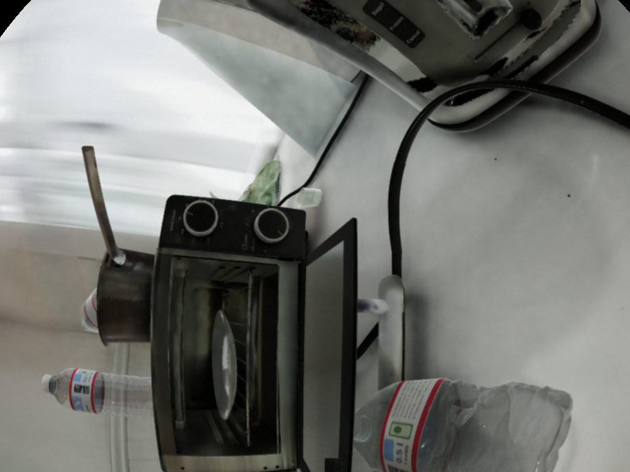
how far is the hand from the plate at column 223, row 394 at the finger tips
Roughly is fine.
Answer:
~31 cm
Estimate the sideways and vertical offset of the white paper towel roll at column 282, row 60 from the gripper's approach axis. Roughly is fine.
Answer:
6 cm left and 41 cm up
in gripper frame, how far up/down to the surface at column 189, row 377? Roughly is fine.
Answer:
2 cm down
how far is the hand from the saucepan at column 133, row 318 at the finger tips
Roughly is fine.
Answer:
~30 cm
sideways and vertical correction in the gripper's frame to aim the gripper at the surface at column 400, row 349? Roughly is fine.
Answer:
5 cm right and 8 cm up
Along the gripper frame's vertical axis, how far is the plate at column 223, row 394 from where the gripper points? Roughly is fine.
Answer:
3 cm down
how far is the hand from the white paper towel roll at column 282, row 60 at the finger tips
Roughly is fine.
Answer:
~42 cm
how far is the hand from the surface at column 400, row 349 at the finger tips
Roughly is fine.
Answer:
~10 cm
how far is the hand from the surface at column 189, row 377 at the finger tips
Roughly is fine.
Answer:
~41 cm
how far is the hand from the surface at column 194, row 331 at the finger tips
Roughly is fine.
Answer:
~42 cm
